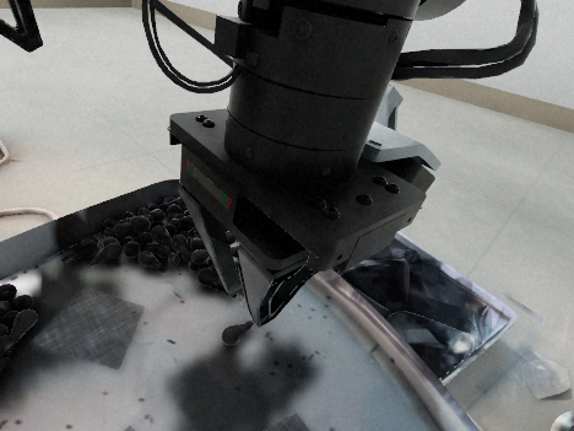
Question: What's the camera depth reading for the steel tray at (313, 343)? Use a full sentence.
Answer: Looking through the camera, the steel tray at (313, 343) is about 0.230 m away.

Question: What's the camera depth reading for the point at (448, 133)? Use a full sentence.
Answer: Looking through the camera, the point at (448, 133) is about 1.247 m away.

Question: What's the camera depth reading for the point at (486, 96)? Use a full sentence.
Answer: Looking through the camera, the point at (486, 96) is about 1.668 m away.

Question: What's the camera depth reading for the point at (485, 150)? Use a full sentence.
Answer: Looking through the camera, the point at (485, 150) is about 1.174 m away.

